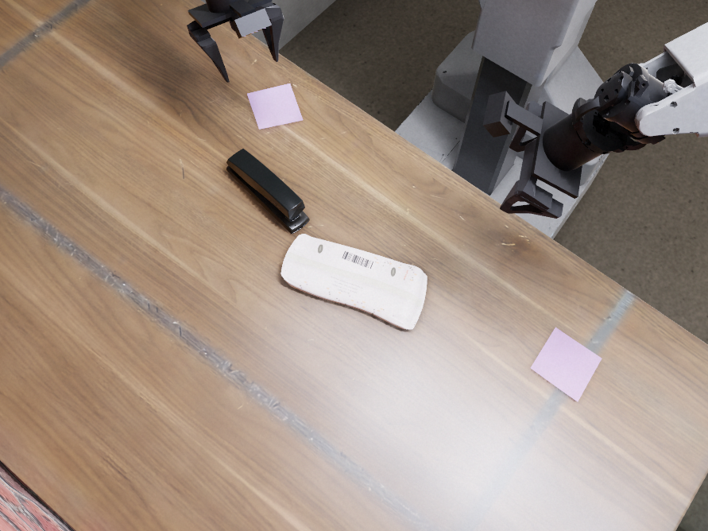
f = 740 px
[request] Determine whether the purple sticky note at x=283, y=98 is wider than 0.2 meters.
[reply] No
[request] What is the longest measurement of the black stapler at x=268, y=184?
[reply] 0.156 meters, roughly.
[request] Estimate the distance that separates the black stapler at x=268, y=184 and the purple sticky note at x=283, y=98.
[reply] ~0.205 meters
